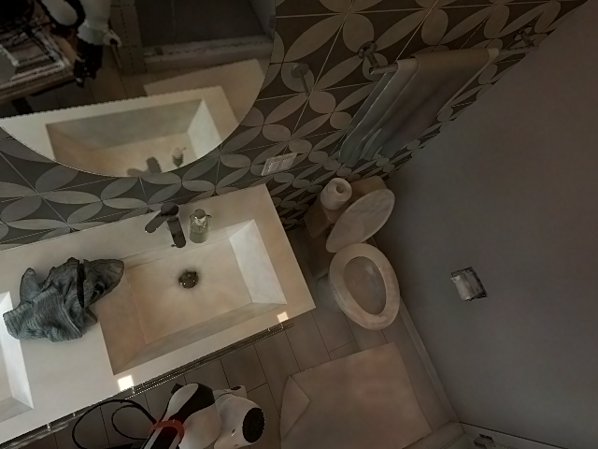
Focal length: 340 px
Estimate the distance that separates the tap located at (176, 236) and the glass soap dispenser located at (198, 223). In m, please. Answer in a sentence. The real-world distance between the tap located at (176, 236) and the glass soap dispenser located at (198, 223) is approximately 0.09 metres.
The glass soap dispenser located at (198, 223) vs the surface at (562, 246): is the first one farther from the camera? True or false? false
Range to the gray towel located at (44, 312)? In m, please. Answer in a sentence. From the lens, the gray towel located at (44, 312) is about 0.91 metres away.
